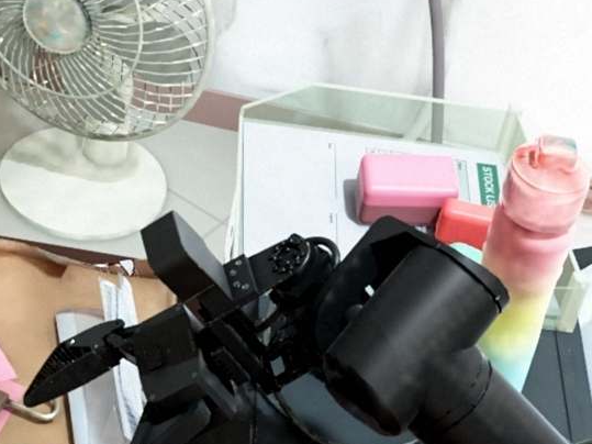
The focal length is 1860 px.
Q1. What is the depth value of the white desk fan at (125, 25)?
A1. 2.72 metres

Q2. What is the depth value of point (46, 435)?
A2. 1.62 metres

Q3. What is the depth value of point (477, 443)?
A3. 1.28 metres

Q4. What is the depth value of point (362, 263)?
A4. 1.31 metres

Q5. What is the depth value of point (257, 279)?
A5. 1.31 metres

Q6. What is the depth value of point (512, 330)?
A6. 1.46 metres

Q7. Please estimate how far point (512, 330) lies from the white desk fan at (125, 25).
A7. 1.38 metres

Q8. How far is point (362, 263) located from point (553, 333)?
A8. 0.36 metres

